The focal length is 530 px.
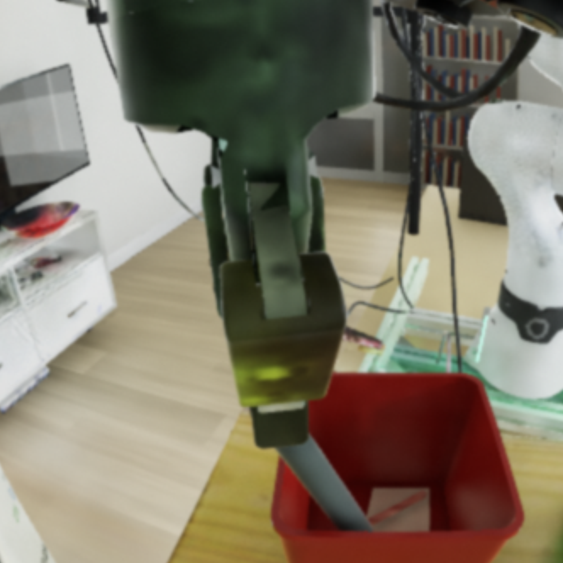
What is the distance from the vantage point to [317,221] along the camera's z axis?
6.05 inches

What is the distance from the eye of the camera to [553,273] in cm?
61.4

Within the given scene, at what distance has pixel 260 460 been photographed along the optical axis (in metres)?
0.404

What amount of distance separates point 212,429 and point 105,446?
386mm

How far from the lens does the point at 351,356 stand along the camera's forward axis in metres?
0.883

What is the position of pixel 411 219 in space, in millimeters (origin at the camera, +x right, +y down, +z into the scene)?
(339, -164, 1348)

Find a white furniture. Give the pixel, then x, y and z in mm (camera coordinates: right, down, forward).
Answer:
(46, 328), at (-943, 176, 1968)

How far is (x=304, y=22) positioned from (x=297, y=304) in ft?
0.213

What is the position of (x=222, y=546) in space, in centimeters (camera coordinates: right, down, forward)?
(-3.8, 18.1, 32.7)

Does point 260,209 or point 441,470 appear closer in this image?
point 260,209

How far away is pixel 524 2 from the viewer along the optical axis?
11.0 centimetres

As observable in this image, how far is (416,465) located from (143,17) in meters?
0.346

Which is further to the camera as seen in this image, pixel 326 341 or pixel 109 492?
pixel 109 492

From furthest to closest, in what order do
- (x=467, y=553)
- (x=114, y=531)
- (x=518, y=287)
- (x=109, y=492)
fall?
(x=109, y=492), (x=114, y=531), (x=518, y=287), (x=467, y=553)

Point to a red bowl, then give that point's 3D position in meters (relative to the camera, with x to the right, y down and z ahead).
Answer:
(43, 229), at (-0.888, -0.209, 1.835)

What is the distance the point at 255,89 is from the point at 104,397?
2033 mm

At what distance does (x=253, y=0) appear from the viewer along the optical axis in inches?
4.23

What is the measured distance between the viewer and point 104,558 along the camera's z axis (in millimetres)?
1282

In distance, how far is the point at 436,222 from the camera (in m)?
1.447
